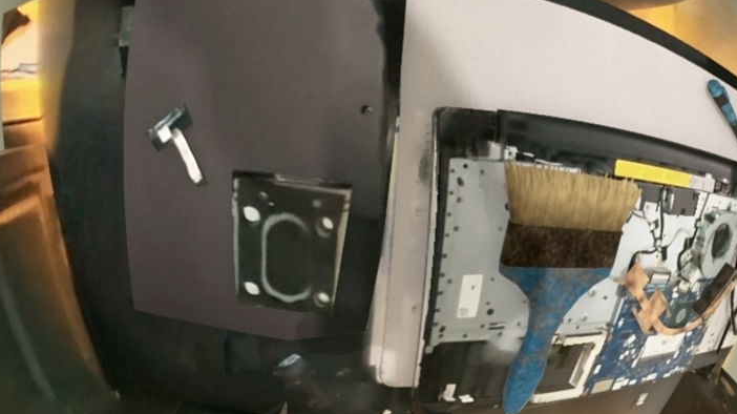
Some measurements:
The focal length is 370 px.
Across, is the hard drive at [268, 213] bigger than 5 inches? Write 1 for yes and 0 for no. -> 0
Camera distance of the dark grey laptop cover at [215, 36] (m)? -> Roughly 0.180 metres
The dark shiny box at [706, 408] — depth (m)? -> Roughly 0.264 metres
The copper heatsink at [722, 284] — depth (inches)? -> Roughly 9.0 inches
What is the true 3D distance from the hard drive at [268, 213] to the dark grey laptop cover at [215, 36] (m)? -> Roughly 0.113 metres
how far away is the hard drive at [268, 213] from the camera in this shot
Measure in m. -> Roughly 0.220 metres
